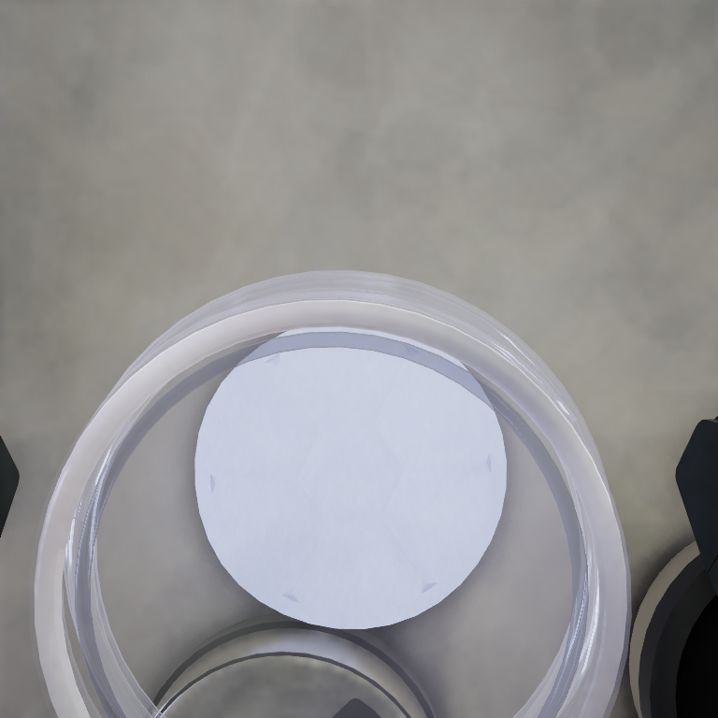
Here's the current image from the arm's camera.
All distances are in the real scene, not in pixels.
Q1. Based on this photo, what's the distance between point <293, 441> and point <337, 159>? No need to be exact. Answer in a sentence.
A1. It comes to 5 centimetres.

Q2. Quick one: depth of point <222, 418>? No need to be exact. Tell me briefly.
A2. Around 13 centimetres.

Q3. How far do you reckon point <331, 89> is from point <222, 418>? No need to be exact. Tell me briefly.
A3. About 7 centimetres.

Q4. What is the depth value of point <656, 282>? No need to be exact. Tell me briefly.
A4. Close to 15 centimetres.

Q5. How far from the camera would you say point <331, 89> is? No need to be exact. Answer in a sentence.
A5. The depth is 15 centimetres.

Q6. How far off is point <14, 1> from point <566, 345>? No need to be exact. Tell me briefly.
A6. 12 centimetres or so.

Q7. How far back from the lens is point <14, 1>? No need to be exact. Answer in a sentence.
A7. I'd say 15 centimetres.

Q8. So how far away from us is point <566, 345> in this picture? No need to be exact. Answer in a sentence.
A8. That's 15 centimetres.

